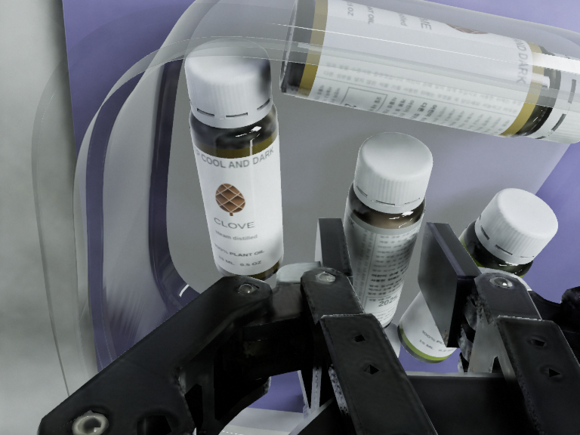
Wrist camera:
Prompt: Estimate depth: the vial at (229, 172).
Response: 5.8 inches

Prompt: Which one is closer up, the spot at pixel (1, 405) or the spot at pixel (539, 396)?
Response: the spot at pixel (539, 396)

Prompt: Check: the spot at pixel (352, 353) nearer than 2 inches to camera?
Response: no

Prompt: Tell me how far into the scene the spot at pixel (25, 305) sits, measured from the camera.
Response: 9.7 inches

